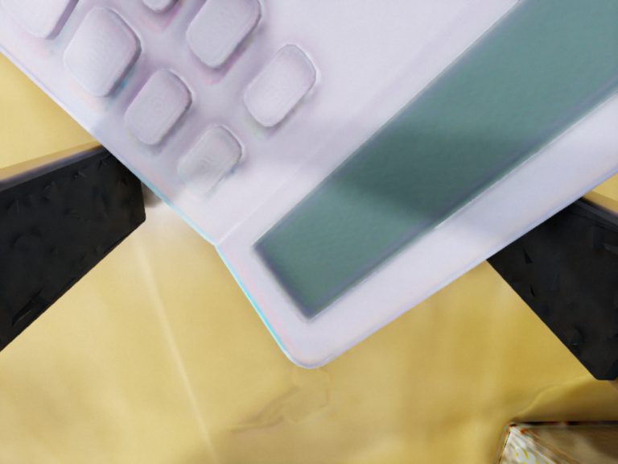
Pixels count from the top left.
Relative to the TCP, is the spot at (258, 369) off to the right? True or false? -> false
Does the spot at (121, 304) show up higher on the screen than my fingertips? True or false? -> False.
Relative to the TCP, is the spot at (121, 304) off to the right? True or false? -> false
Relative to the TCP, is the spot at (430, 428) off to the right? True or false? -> true
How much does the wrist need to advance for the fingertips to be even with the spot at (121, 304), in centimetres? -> It's 0.7 cm.
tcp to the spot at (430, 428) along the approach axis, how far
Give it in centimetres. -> That'd be 0.6 cm.
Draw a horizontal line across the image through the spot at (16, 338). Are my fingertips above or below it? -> In the image, the fingertips are above the spot at (16, 338).
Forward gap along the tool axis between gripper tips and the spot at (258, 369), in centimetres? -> 0.6 cm along the approach axis.
